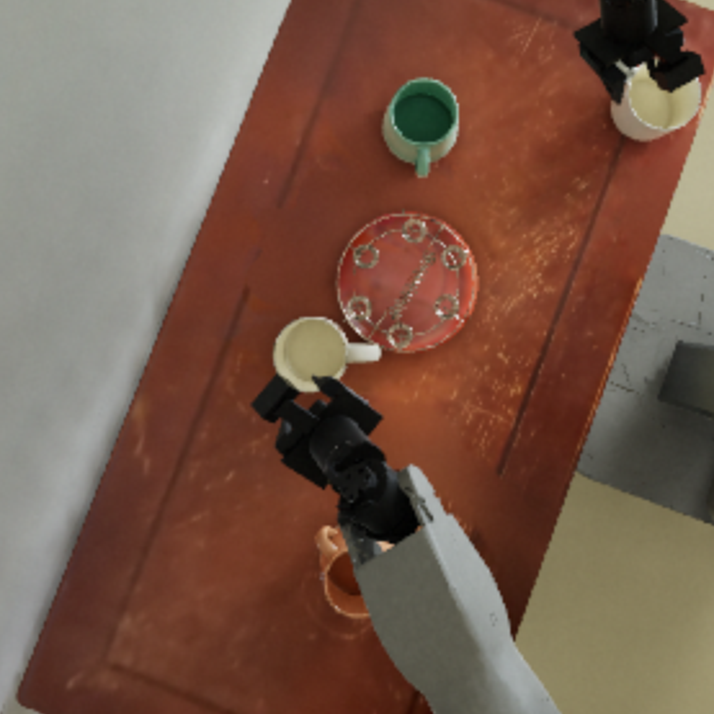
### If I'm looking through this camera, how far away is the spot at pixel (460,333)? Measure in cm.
Around 116.4 centimetres.

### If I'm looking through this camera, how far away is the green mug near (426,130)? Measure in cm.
Around 114.1 centimetres.

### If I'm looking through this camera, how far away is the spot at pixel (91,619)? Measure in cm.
Around 119.9 centimetres.

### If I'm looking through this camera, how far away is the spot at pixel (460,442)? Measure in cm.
Around 117.3 centimetres.

